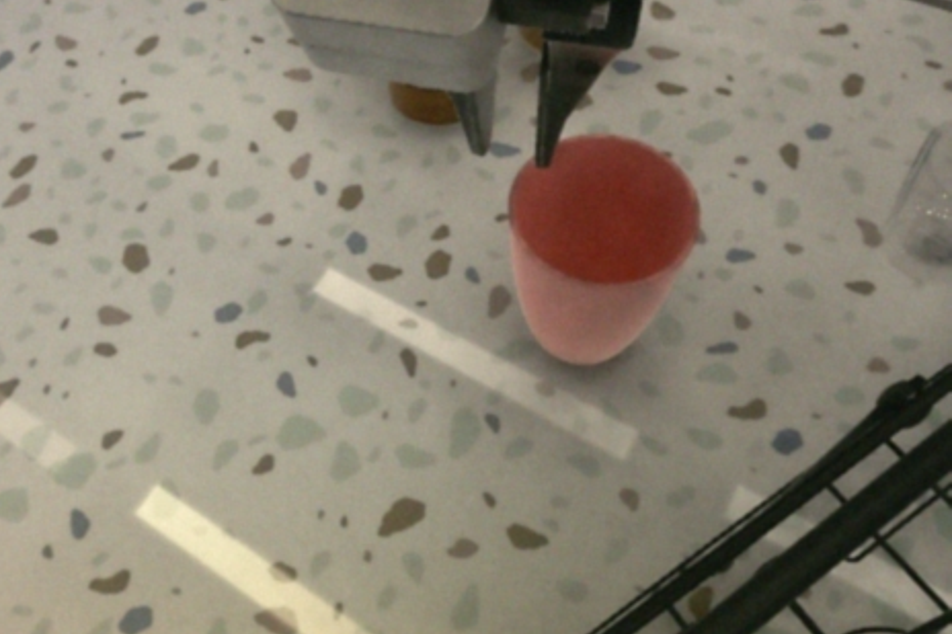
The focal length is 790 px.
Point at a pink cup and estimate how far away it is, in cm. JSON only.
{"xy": [614, 265], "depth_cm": 41.4}
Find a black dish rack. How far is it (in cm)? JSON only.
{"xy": [903, 489], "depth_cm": 10.2}
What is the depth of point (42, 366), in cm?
43.2
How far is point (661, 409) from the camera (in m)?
0.393
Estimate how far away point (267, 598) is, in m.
0.362
